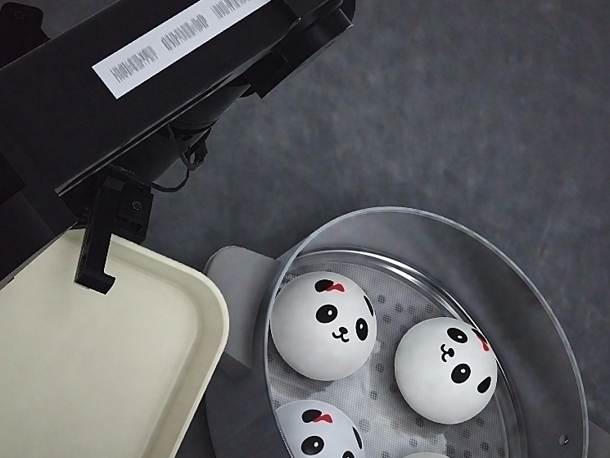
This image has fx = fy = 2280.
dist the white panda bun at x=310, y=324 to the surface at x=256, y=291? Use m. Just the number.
0.06
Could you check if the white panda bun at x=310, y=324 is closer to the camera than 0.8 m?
no
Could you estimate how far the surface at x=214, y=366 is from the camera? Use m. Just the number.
1.29
